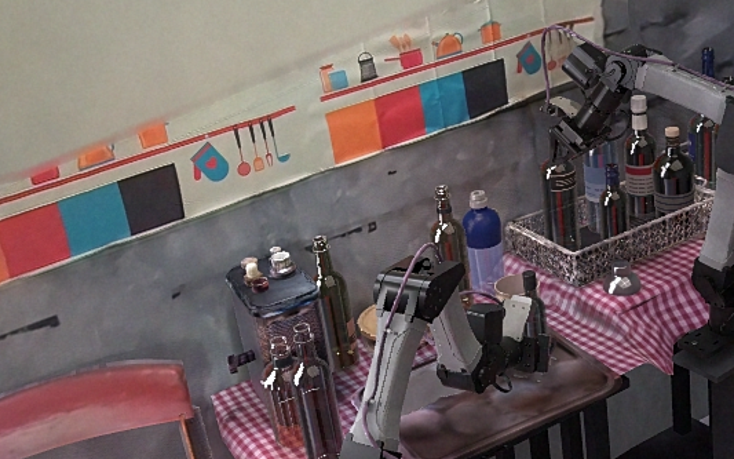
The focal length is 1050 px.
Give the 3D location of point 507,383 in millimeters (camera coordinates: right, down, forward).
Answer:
(256, 281, 1910)

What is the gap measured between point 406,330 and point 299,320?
358 mm

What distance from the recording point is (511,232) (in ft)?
7.451

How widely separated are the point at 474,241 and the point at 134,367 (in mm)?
742

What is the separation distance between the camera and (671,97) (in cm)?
178.4

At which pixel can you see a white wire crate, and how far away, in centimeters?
[591,270], 217.4 centimeters

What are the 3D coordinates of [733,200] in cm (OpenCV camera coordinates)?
(62.7, -4.9, 177.2)

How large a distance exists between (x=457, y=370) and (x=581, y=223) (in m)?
0.770

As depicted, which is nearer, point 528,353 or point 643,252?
point 528,353

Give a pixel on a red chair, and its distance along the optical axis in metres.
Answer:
[11,430], 1.768 metres

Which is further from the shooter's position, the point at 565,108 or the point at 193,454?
the point at 565,108

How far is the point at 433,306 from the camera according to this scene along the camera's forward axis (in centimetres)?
154.8

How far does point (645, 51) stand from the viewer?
1.836 meters

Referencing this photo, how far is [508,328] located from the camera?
6.131 ft

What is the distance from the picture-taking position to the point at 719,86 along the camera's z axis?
1734 mm

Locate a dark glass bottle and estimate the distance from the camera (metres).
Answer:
[310,378], 1.676 metres

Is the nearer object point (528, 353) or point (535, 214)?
point (528, 353)

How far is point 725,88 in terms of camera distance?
67.98 inches

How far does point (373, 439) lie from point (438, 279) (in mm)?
249

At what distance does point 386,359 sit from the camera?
5.034 ft
